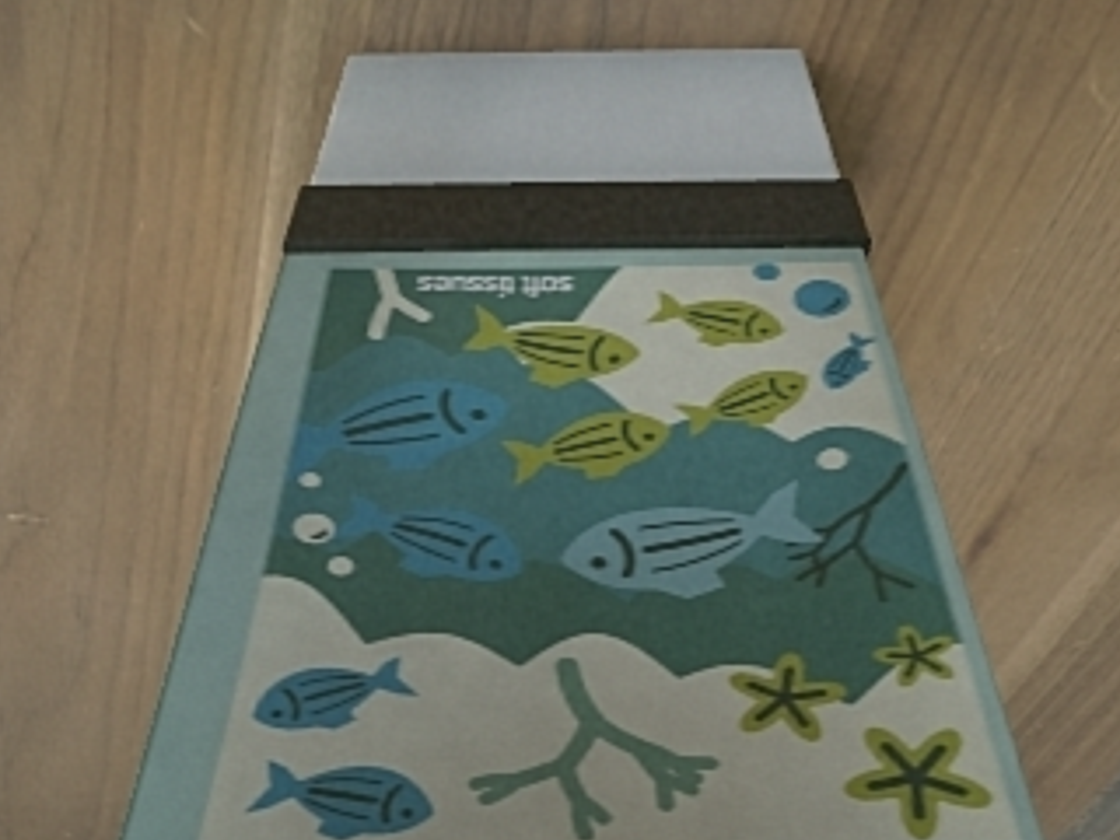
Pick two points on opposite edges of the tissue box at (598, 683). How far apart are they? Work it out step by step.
True size ≈ 11.5 cm
Edge pixels: (182, 606), (1021, 763)
Size in pixels = √((1021 - 182)² + (763 - 606)²) = 854 px
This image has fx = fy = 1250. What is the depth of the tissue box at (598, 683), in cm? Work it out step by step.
Distance = focal length × true size / size in pixels = 1250 × 11.5 / 854 = 16.8 cm
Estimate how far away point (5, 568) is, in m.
0.43
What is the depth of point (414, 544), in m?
0.19
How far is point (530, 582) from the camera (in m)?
0.19
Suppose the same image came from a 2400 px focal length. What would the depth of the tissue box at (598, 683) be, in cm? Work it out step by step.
Distance = focal length × true size / size in pixels = 2400 × 11.5 / 854 = 32.3 cm
